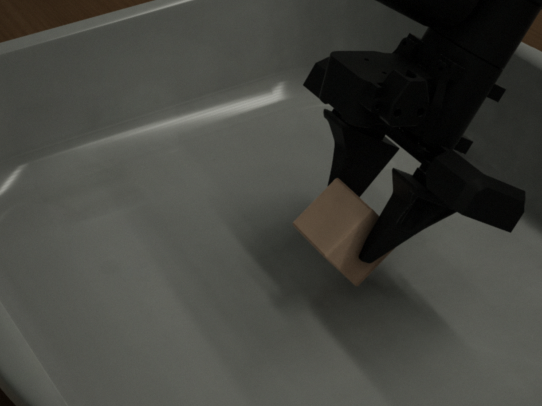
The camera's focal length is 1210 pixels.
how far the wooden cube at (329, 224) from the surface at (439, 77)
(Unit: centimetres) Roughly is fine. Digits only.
12
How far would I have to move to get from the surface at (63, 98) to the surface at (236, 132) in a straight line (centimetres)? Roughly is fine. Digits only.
15
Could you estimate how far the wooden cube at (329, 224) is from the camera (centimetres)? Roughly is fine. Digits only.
81
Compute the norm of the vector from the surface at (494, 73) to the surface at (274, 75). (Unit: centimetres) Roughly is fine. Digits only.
32
